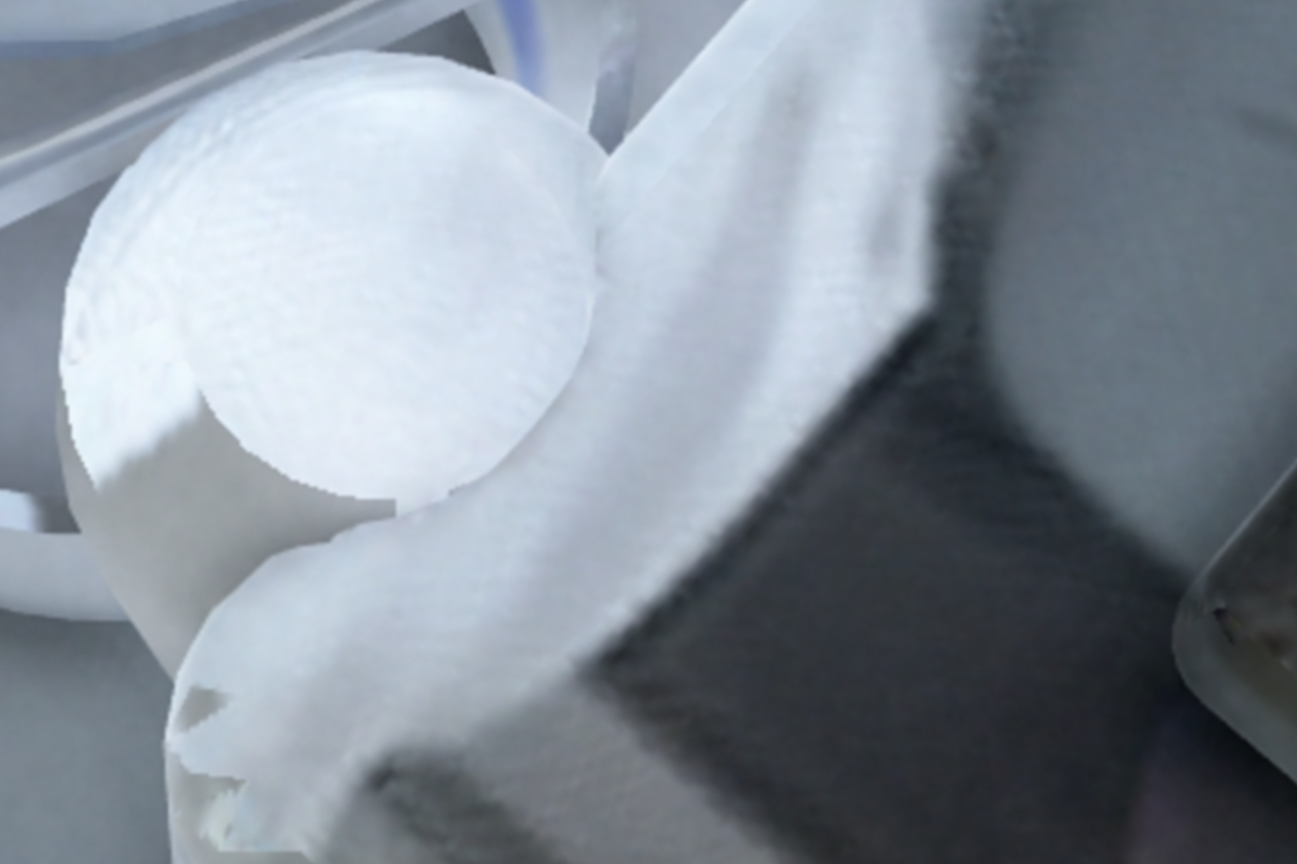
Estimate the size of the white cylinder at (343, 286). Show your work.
Real size ≈ 4.7 cm
Edge pixels: (62, 472), (584, 128)
Size in the image = √((584 - 62)² + (472 - 128)²) = 625 px
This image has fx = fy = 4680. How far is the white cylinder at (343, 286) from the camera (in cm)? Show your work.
Distance = focal length · real size / size in the image = 4680 · 4.7 / 625 = 35.2 cm
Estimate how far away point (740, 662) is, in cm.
33.8
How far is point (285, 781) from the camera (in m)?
0.335
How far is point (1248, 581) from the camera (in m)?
0.320
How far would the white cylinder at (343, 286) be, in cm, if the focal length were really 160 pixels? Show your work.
Distance = focal length · real size / size in the image = 160 · 4.7 / 625 = 1.2 cm
